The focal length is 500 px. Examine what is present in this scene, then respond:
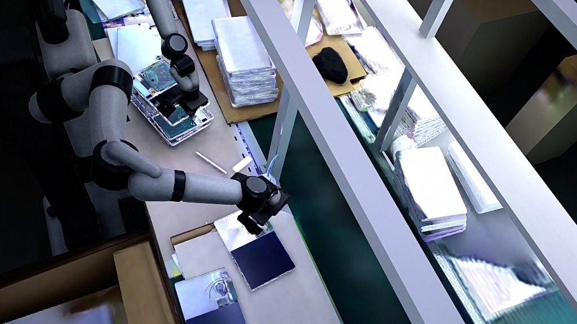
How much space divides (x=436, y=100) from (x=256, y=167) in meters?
0.660

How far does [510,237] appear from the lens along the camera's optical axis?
5.442 ft

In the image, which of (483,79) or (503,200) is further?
(483,79)

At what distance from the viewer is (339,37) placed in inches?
80.00

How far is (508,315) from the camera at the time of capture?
1.511 m

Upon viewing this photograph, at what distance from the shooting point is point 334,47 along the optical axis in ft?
6.557

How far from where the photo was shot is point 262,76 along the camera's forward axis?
5.548ft

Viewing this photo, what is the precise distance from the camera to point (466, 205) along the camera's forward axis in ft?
5.578

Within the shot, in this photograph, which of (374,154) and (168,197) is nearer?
(168,197)

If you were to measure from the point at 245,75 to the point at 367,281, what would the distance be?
0.764m

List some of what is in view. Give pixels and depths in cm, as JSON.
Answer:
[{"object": "white-framed teal panel", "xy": [154, 85], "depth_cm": 164.8}]

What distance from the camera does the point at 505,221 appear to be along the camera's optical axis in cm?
168.9

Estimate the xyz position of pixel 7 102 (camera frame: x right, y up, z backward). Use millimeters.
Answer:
(-696, 147, -1243)

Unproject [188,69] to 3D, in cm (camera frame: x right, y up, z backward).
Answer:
(-28.6, 26.5, -143.9)

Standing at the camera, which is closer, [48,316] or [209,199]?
[209,199]

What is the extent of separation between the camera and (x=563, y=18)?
3.383 feet

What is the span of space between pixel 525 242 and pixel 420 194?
1.403 ft

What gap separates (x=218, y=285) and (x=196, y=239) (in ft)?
0.513
